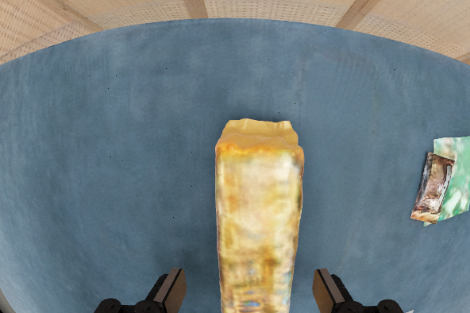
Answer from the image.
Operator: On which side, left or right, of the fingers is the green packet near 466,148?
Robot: Right, as far as I can tell.
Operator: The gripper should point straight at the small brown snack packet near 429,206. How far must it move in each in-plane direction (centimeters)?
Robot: 19.4 centimeters to the right and 1.7 centimeters up should do it.
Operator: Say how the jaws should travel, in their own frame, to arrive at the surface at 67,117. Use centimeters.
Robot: 19.4 centimeters to the left, 11.4 centimeters up and 4.5 centimeters forward to get there.
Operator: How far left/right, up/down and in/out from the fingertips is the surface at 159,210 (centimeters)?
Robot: Estimate: 8.0 centimeters to the left, 3.0 centimeters up and 4.7 centimeters forward.
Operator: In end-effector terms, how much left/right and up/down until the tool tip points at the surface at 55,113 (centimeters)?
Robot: Just 21.6 centimeters to the left and 11.8 centimeters up.
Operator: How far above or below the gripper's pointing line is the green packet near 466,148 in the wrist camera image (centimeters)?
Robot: 7.7 centimeters up relative to the gripper axis.
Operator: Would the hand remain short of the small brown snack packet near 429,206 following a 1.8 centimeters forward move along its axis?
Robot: yes
